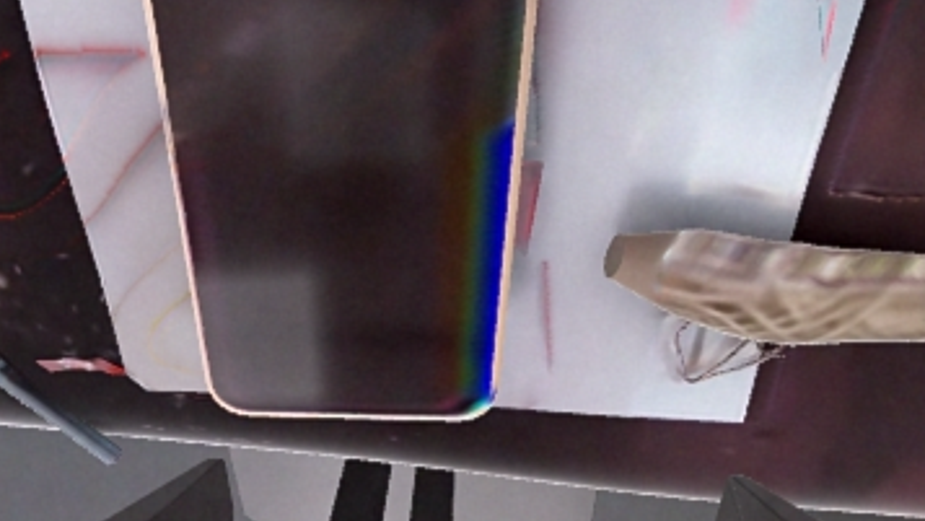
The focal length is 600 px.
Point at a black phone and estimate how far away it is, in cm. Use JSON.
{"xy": [304, 60], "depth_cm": 11.9}
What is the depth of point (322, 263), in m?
0.140
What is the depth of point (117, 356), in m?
0.205
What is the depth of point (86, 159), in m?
0.170
